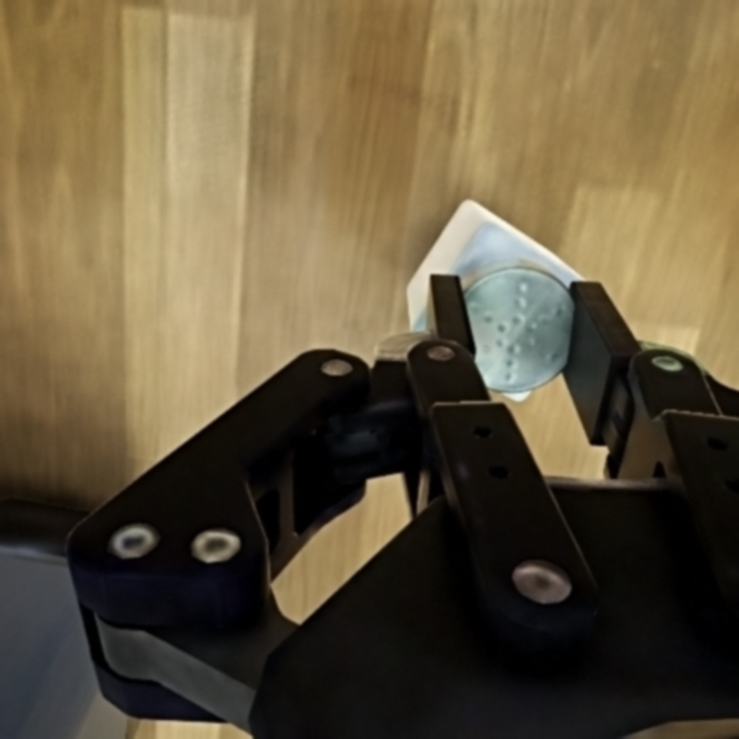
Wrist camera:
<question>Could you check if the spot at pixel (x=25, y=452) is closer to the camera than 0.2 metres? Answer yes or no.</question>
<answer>no</answer>
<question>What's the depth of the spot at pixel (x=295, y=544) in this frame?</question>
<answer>11.6 centimetres</answer>
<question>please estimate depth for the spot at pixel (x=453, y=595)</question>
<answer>8.2 centimetres</answer>
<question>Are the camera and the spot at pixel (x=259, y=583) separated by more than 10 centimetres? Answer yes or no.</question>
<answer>no</answer>
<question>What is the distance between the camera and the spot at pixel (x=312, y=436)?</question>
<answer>13.1 centimetres</answer>
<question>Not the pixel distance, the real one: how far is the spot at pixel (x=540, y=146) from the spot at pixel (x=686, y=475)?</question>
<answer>16.0 centimetres</answer>
